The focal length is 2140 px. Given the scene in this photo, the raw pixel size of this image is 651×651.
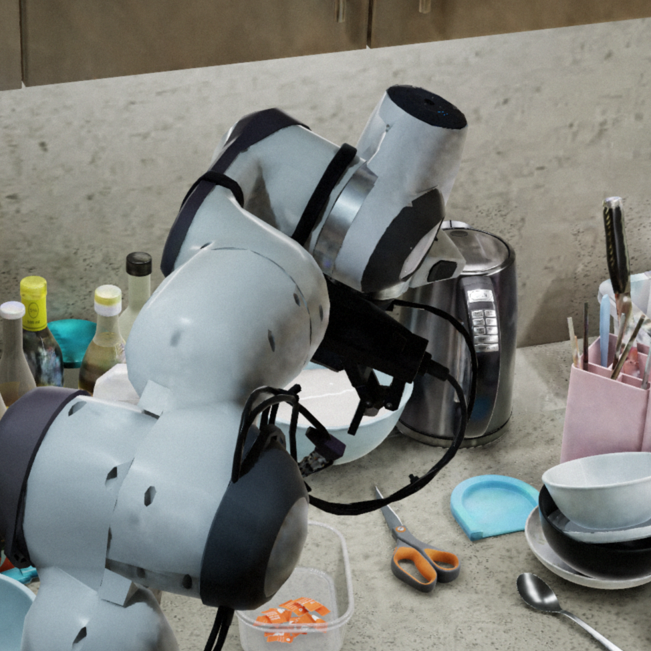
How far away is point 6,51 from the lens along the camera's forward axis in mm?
2074

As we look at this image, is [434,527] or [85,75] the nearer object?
[85,75]

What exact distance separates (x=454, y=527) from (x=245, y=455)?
1169 millimetres

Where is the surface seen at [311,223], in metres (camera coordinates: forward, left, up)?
(1.666, 0.011, 0.079)

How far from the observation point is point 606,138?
2.741 m

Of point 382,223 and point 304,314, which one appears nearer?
point 304,314

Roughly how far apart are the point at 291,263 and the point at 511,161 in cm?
127.6

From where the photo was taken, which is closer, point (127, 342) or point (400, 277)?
point (127, 342)

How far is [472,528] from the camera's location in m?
2.479

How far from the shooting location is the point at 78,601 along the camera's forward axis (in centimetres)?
136.6

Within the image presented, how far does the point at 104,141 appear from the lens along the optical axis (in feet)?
8.184

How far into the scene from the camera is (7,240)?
251.4 cm

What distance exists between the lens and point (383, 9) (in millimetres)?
2199

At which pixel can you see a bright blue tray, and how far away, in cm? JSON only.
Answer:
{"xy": [497, 509], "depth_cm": 253.0}

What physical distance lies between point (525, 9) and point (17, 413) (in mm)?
1042

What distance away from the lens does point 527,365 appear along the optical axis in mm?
2821

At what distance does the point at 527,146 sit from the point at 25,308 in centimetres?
70.3

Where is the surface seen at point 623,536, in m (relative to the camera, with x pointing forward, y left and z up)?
(2.332, -0.324, -0.229)
